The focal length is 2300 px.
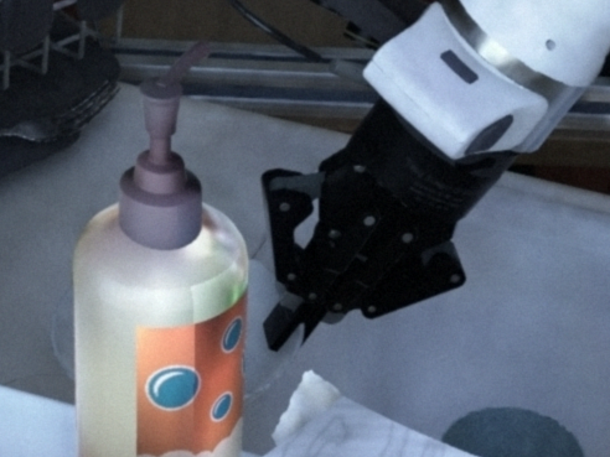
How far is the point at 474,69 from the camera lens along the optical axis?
3.661 feet

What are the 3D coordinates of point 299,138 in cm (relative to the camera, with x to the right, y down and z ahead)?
(-0.4, -6.1, 154.2)

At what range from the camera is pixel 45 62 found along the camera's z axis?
4.869 ft

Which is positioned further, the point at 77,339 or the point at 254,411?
the point at 254,411

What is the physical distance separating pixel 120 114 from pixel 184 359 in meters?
0.788

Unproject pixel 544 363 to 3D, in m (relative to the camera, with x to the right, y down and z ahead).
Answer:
(0.155, 0.087, 1.486)

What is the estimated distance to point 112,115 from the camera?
5.104 feet

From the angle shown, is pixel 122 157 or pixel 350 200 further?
pixel 122 157

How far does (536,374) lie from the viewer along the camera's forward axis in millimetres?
1493

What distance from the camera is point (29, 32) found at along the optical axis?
145.3cm

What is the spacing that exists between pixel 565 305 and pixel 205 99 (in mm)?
370

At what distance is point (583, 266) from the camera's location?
56.75 inches

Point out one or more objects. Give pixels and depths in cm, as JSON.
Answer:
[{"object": "soap bottle", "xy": [135, 415], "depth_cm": 79.7}]

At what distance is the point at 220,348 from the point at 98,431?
5.7cm

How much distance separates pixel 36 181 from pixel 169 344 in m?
0.726

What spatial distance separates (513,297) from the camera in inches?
57.89

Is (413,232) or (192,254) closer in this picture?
(192,254)

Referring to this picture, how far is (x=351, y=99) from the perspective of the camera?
1.709 m
